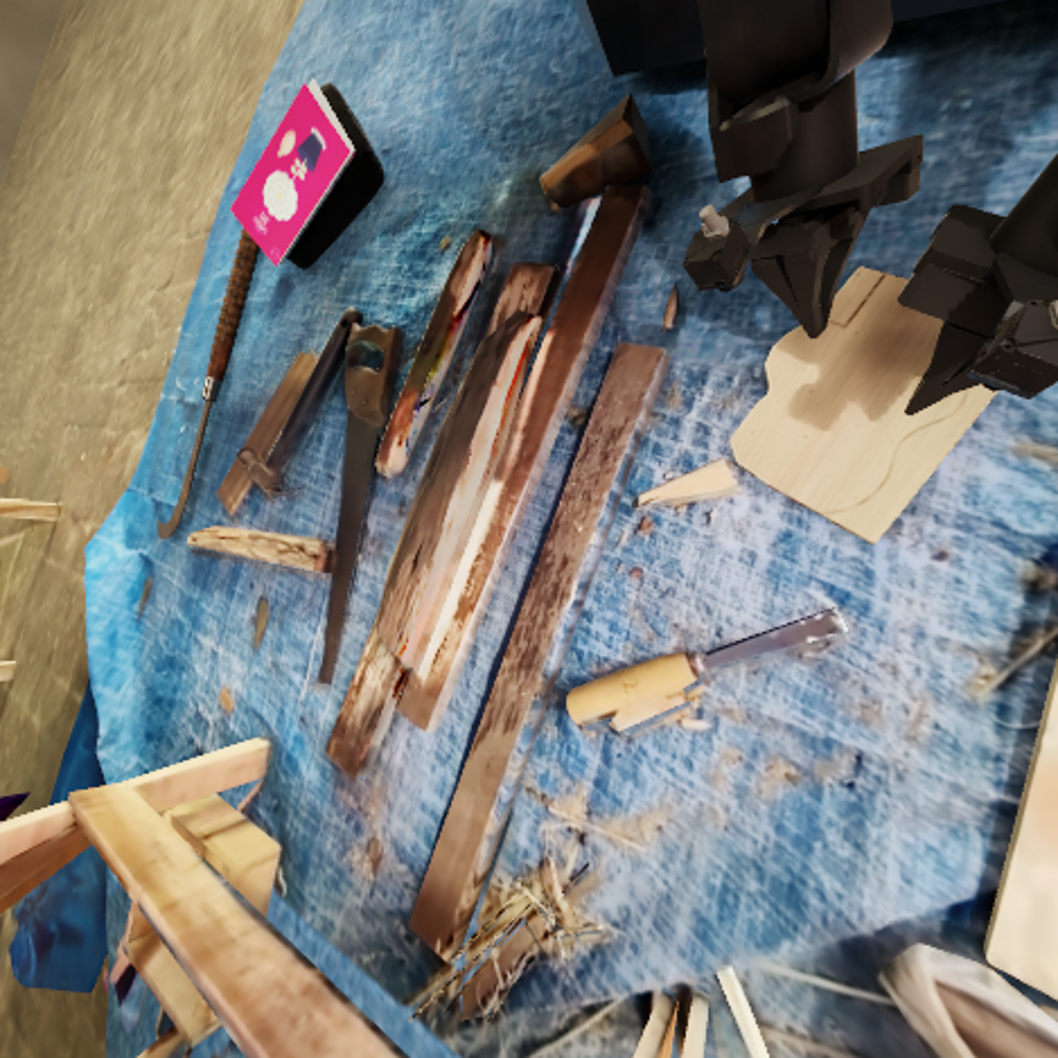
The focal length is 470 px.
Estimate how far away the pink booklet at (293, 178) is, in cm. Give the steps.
Real size ≈ 21.8 cm
Endpoints: (256, 243), (333, 111)
Apparent size = √((333 − 256)² + (243 − 111)²) = 153 px
Distance = focal length × real size ÷ apparent size = 470 × 21.8 ÷ 153 = 67.0 cm
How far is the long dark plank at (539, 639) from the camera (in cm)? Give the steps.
Real size ≈ 60.7 cm
Endpoints: (430, 947), (645, 345)
Apparent size = √((645 − 430)² + (947 − 345)²) = 639 px
Distance = focal length × real size ÷ apparent size = 470 × 60.7 ÷ 639 = 44.6 cm
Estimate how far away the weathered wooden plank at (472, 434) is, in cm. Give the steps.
Real size ≈ 38.6 cm
Endpoints: (392, 650), (520, 309)
Apparent size = √((520 − 392)² + (650 − 309)²) = 364 px
Distance = focal length × real size ÷ apparent size = 470 × 38.6 ÷ 364 = 49.8 cm
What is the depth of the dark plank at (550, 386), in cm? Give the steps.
Real size ≈ 60.7 cm
Endpoints: (414, 723), (632, 185)
Apparent size = √((632 − 414)² + (723 − 185)²) = 580 px
Distance = focal length × real size ÷ apparent size = 470 × 60.7 ÷ 580 = 49.2 cm
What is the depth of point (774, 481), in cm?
38.0
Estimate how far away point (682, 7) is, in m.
0.42
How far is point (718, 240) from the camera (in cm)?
25.5
